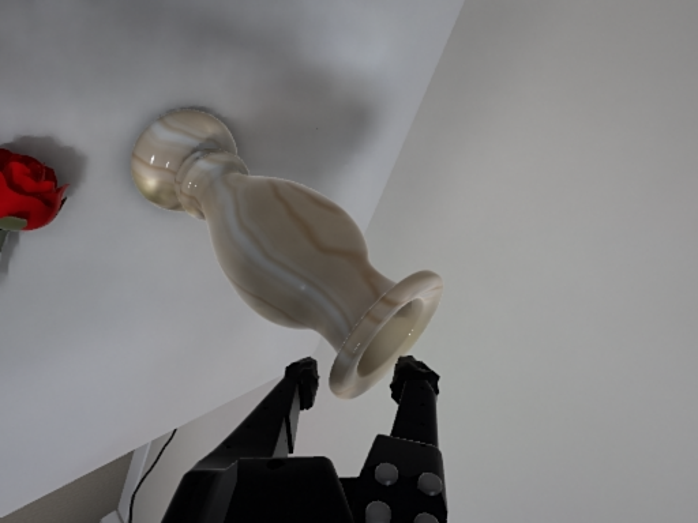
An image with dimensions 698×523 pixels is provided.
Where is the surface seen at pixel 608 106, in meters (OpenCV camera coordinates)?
(0.412, -0.245, 0.587)

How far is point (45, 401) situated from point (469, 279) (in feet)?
2.178

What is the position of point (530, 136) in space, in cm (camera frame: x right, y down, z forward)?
(32.3, -22.1, 65.6)

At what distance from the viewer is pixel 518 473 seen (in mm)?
717

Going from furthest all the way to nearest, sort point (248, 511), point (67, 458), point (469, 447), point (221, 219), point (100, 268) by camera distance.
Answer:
point (469, 447) → point (67, 458) → point (100, 268) → point (221, 219) → point (248, 511)

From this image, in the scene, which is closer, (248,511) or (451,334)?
(248,511)

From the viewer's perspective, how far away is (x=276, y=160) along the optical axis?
32.5cm

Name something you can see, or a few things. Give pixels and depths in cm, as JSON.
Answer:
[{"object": "marble vase", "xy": [195, 158], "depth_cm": 23.0}]

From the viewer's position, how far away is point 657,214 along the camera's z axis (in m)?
0.562

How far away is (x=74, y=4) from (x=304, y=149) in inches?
7.40

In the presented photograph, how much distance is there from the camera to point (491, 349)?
0.729 metres

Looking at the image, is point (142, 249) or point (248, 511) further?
point (142, 249)

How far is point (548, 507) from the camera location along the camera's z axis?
68.9 cm

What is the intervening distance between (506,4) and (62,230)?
770 millimetres

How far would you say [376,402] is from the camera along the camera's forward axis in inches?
35.66

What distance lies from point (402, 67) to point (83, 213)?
0.309 metres

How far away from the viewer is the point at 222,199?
0.199 meters

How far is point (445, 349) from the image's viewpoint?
30.99 inches
